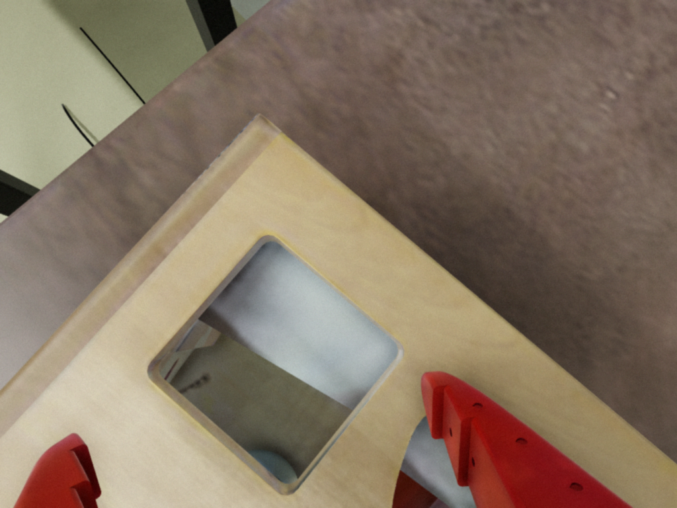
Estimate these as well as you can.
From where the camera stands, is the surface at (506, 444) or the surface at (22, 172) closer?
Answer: The surface at (506, 444).
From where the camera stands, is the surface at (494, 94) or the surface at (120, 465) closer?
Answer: The surface at (120, 465).
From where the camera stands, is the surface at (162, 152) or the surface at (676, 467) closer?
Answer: The surface at (676, 467).
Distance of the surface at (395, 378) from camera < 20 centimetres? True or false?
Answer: True.
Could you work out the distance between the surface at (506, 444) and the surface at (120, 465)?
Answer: 8.2 centimetres.
